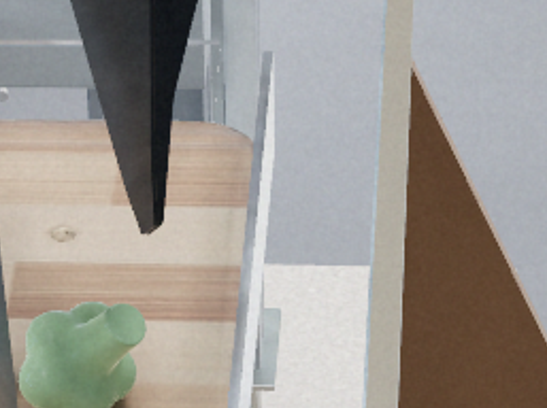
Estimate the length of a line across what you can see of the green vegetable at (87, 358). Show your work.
Physical size ≈ 3.0 cm
Opposite edges: (25, 346), (136, 369)
Size in pixels = sqrt((136 - 25)^2 + (369 - 346)^2) = 113 px
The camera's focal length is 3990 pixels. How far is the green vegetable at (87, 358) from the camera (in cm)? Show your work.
Distance = focal length * physical size / size in pixels = 3990 * 3.0 / 113 = 105.9 cm
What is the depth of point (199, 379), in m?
1.079
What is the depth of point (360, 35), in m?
2.281
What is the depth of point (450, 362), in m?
1.277
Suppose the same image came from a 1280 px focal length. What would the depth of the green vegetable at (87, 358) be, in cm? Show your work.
Distance = focal length * physical size / size in pixels = 1280 * 3.0 / 113 = 34.0 cm
